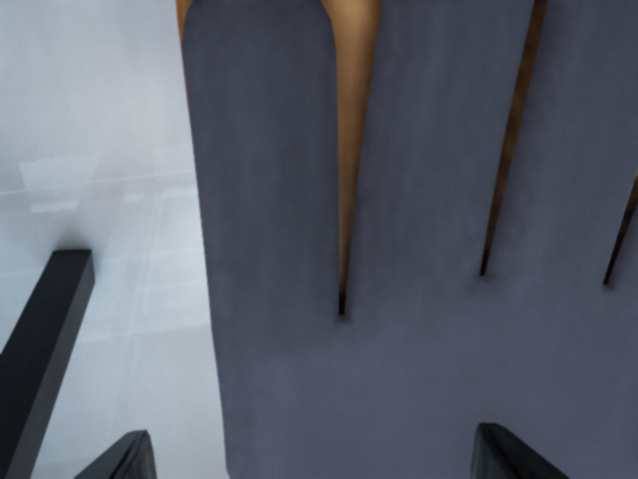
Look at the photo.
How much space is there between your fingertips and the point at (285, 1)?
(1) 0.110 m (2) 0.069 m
2
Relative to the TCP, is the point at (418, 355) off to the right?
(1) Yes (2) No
1
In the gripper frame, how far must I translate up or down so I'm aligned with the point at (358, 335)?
0.009 m up.
